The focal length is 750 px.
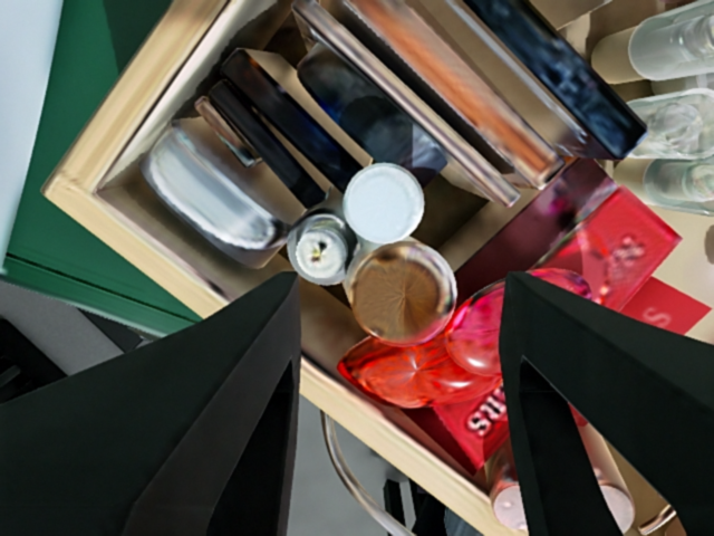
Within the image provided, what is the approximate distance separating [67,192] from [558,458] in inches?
4.99

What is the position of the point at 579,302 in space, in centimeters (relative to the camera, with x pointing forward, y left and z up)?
(8.9, -2.6, -0.4)

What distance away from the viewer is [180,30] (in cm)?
16.6

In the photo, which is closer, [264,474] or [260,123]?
[264,474]

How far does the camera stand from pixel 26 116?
25.5 centimetres

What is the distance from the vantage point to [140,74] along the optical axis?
6.61 inches

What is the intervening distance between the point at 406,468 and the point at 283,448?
0.309ft

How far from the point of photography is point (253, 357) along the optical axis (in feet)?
0.239

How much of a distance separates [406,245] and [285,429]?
2.95 inches

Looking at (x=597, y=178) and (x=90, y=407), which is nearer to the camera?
(x=90, y=407)

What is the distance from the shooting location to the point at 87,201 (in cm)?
17.3

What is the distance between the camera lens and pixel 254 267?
0.651ft

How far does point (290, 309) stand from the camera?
0.323 ft

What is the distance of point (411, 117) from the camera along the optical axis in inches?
6.60

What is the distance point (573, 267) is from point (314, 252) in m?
0.065

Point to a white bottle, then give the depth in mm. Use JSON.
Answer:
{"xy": [375, 210], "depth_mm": 160}

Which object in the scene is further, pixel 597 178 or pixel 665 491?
pixel 597 178

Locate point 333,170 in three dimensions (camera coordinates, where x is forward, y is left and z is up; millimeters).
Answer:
(194, 6, 25)
